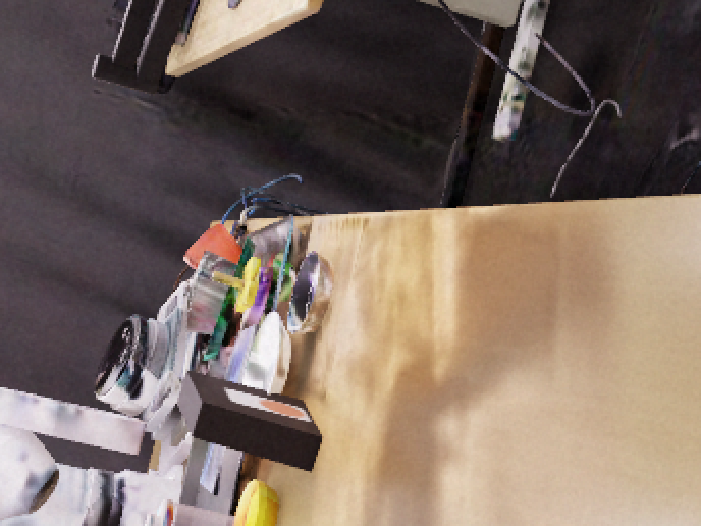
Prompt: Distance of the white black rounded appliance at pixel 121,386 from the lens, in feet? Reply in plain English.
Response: About 8.3 ft from the camera.

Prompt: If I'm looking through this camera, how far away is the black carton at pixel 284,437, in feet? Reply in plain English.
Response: Roughly 6.4 ft from the viewpoint.

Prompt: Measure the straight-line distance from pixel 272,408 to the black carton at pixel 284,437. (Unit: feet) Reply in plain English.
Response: They're about 0.2 ft apart.

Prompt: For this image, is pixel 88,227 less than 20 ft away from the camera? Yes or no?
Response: yes

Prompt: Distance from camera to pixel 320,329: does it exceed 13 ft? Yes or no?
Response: no

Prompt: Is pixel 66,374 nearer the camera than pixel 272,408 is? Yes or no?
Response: no

